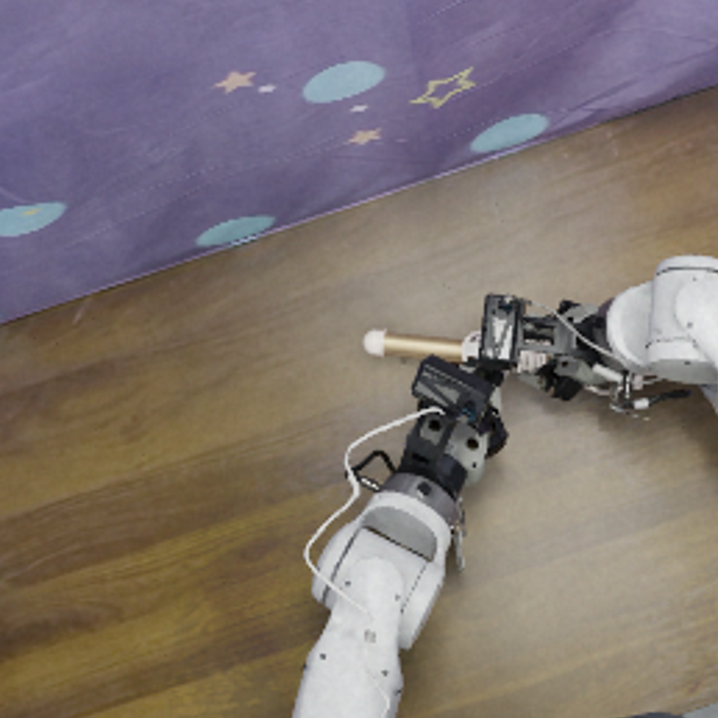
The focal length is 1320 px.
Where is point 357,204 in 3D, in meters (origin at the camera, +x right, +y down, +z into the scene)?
(-0.001, -0.171, 1.441)

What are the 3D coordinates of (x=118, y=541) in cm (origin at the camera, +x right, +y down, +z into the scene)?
(-25.1, 18.7, 140.5)

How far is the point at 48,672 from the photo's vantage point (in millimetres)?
1390

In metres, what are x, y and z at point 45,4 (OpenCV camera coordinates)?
(-0.204, -0.232, 0.842)

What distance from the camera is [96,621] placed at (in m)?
1.394

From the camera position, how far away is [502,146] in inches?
56.08

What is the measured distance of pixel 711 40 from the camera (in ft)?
3.937

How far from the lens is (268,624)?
1375mm

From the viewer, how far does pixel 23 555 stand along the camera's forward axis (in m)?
1.413

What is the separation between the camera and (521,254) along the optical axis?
141.3cm

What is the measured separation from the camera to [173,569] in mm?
1395

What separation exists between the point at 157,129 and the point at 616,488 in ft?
1.988

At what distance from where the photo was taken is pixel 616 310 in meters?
1.200
